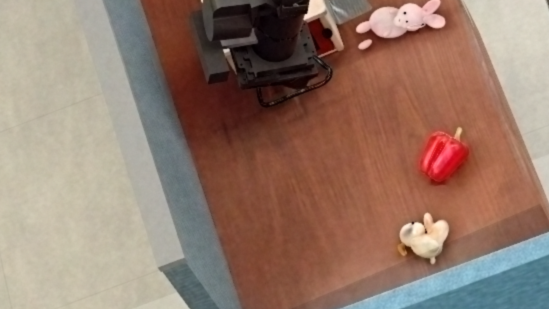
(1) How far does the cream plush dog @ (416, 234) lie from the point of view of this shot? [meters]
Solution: 4.11 m.
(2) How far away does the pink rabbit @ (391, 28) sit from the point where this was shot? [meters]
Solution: 4.28 m.
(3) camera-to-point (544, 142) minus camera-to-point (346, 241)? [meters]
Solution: 0.86 m.
